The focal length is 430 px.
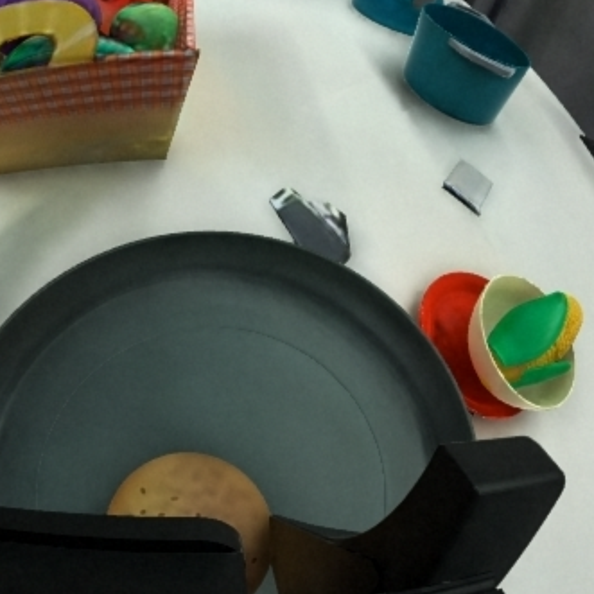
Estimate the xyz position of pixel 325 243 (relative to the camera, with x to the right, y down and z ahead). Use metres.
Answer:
(0.018, -0.033, 0.270)

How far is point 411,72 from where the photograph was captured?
1.261 ft

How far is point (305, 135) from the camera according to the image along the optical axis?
12.76 inches

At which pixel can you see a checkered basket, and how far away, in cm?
[72,115], 21.8 cm

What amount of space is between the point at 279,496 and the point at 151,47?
0.26 meters

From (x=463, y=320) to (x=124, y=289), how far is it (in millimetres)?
203

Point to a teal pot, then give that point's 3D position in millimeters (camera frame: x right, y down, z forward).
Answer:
(460,83), at (157, -195, 351)

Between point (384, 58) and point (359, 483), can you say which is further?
point (384, 58)

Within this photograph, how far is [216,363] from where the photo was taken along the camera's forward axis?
0.21 m

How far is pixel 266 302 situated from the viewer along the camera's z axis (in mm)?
234

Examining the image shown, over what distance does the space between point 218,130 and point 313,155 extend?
7.3 centimetres

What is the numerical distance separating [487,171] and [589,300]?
0.459 ft

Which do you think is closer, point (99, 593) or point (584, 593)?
point (99, 593)

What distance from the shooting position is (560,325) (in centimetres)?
21.0

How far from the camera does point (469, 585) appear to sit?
0.04 meters

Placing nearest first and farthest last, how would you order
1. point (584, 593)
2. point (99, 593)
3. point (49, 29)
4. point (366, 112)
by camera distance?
point (99, 593)
point (49, 29)
point (584, 593)
point (366, 112)

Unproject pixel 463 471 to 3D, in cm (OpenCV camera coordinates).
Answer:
(2.3, 2.1, 5.1)

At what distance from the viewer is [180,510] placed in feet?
0.43

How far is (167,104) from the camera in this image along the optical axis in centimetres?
23.0
